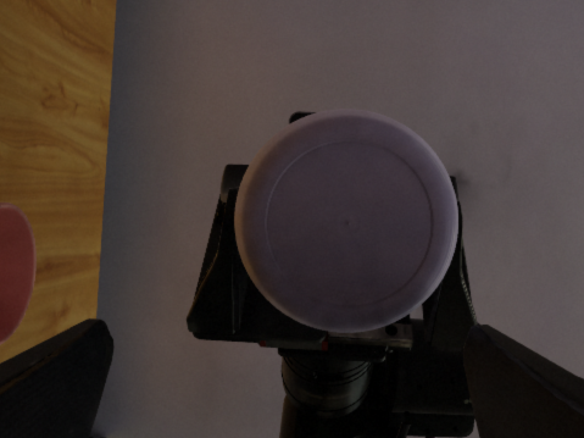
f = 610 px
So how far away from us is the purple cup at 312,226 in this picture?
a. 258 mm b. 149 mm c. 446 mm
Answer:
b.
Which is closer: pixel 126,67, pixel 24,378?
a. pixel 24,378 b. pixel 126,67
Answer:
a.
I'd like the distance from the camera to pixel 569,168.
a. 1736 mm b. 380 mm c. 812 mm d. 3710 mm
Answer:
c.
Is pixel 173,315 less than 450 mm away from where the picture was taken?
a. No b. Yes
Answer:
a.
distance the purple cup at 312,226 and pixel 173,315
a. 236 mm b. 416 mm c. 733 mm
Answer:
c.
distance from camera to pixel 255,391?
a. 1715 mm b. 846 mm c. 418 mm
Answer:
b.
depth of pixel 491,319
a. 823 mm b. 127 mm c. 441 mm d. 236 mm
Answer:
a.
